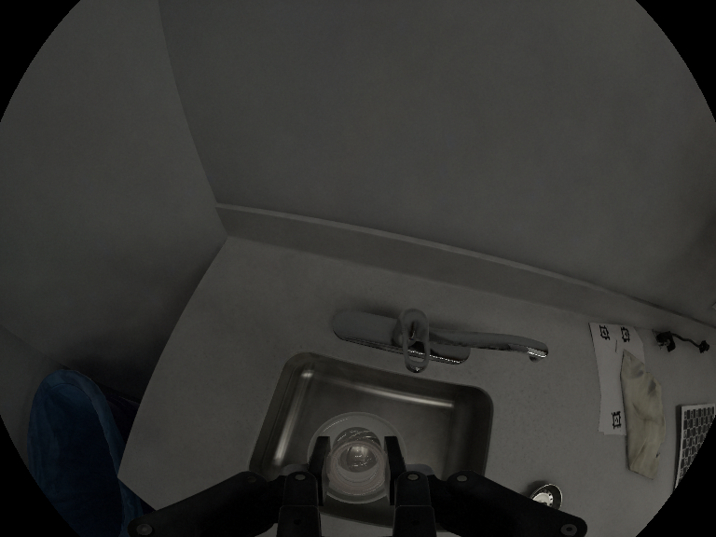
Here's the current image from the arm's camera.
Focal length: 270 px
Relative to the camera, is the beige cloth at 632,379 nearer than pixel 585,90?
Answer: nope
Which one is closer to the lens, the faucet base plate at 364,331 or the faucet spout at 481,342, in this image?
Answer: faucet spout
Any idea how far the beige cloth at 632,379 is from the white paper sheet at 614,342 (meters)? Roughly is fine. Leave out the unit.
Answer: 0.11
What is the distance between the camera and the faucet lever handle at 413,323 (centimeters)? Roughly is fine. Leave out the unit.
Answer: 37
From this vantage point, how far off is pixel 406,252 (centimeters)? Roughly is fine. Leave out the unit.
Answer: 49
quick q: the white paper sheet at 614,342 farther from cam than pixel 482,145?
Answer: yep
